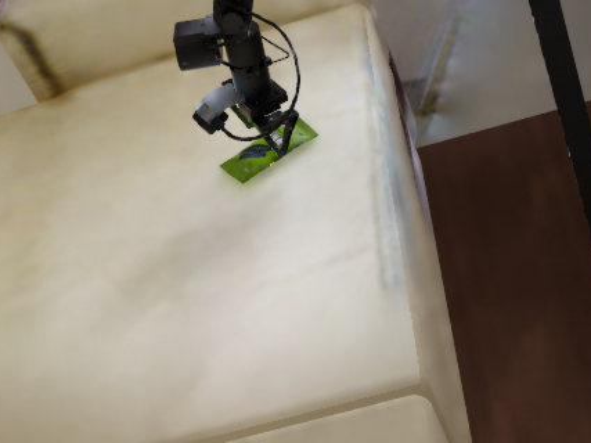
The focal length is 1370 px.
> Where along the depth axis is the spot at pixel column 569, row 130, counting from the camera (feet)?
7.0ft
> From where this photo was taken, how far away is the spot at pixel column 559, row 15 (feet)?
6.5ft
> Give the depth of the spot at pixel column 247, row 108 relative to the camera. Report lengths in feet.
6.7ft
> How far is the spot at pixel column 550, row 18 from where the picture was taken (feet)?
6.5ft
